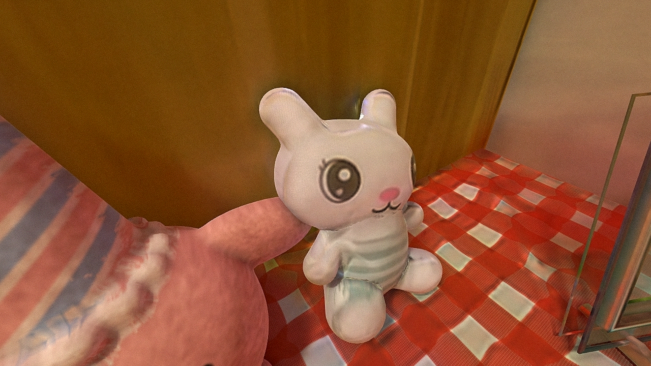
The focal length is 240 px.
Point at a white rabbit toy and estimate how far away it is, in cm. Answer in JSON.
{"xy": [332, 183], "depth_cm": 14.6}
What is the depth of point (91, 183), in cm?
14.7
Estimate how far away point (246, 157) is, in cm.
19.1
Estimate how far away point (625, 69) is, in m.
0.250
